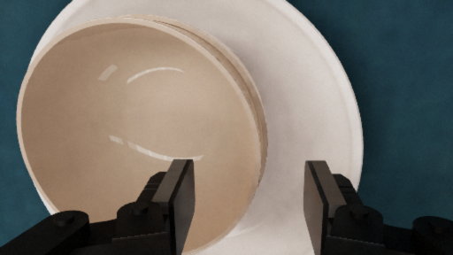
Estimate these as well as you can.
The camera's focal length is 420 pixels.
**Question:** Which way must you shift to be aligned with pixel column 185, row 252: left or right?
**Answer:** Left.

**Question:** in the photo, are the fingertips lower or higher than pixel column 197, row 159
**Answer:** Lower.

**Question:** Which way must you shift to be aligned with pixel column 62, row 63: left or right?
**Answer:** Left.

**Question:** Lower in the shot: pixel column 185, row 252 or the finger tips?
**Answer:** Pixel column 185, row 252.

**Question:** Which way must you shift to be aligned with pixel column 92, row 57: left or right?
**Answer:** Left.

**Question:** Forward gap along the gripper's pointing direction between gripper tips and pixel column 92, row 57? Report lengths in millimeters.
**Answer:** 73 mm.

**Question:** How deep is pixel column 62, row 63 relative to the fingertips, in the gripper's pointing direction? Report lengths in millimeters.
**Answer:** 57 mm.

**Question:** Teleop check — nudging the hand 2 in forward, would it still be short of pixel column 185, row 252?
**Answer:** No.

